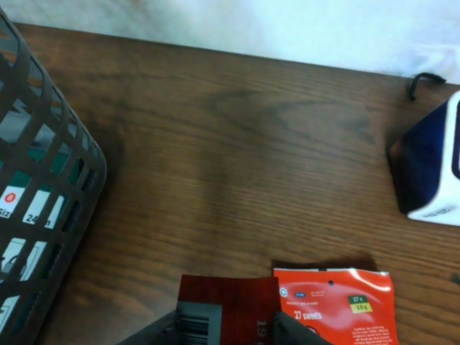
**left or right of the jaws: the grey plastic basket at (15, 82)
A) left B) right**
A

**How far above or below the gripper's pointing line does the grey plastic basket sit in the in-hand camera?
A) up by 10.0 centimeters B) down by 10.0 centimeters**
A

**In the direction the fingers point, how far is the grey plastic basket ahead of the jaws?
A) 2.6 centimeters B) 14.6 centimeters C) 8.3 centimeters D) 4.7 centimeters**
D

